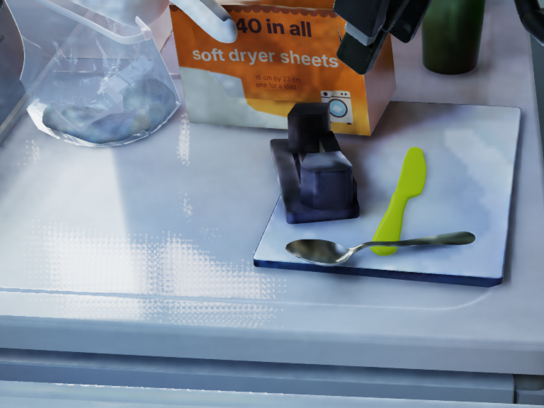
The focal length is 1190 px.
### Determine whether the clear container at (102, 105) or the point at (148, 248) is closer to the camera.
the point at (148, 248)

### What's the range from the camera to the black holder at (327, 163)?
96.2 centimeters

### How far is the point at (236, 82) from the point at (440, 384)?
38.6 centimeters

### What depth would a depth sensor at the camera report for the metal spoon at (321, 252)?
92.1 centimeters

